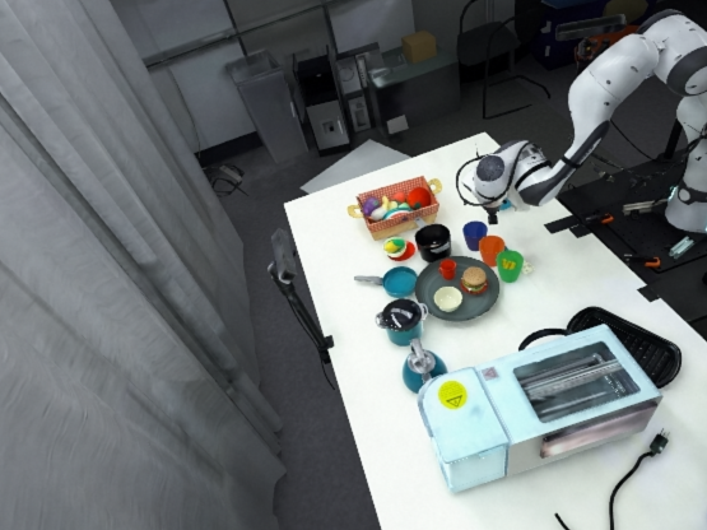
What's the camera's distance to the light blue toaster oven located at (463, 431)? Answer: Around 3.0ft.
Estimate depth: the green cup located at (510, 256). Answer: It's 4.5ft away.
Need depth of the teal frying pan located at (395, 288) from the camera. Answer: 4.8ft or so.
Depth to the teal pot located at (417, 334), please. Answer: Estimated at 4.2ft.
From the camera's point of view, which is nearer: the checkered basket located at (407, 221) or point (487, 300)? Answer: I'd say point (487, 300).
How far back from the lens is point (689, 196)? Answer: That's 4.2ft.
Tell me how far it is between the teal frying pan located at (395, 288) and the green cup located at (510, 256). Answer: Around 1.2ft.
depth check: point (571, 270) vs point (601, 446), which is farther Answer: Point (571, 270) lies farther out.
